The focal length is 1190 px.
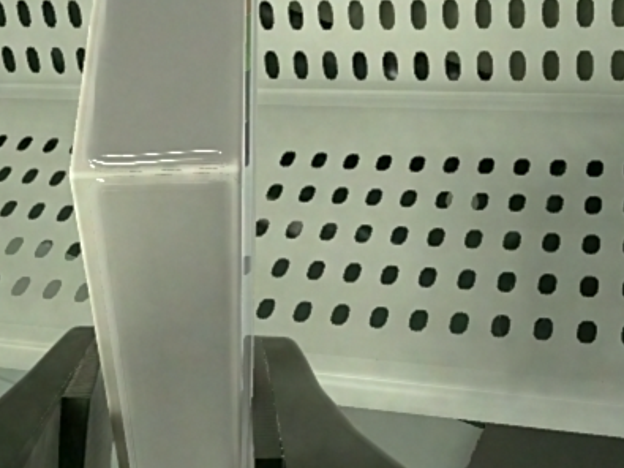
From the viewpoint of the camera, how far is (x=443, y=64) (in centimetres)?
35.9

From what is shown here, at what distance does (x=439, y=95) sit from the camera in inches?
14.30

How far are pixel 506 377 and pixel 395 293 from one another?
40mm

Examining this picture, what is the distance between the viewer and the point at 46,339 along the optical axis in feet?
1.034

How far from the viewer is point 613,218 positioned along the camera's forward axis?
0.313 m

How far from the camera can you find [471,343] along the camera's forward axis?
28.9 cm

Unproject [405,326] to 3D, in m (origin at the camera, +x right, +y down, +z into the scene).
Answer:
(0.023, 0.023, 0.297)

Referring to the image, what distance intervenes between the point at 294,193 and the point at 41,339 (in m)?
0.083

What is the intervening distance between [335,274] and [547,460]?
0.142 metres

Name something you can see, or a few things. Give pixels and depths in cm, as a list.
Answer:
- flat rectangular pack (188, 427): 11.9 cm

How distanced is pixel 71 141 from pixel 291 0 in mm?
85

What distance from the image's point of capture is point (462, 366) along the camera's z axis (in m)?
0.284

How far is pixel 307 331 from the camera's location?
0.302 meters

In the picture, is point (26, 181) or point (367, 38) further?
point (26, 181)

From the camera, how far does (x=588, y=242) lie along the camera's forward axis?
0.367m

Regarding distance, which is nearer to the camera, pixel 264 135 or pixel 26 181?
pixel 264 135

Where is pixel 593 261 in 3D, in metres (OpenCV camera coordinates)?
(0.071, 0.007, 0.303)

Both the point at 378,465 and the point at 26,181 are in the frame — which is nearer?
the point at 378,465
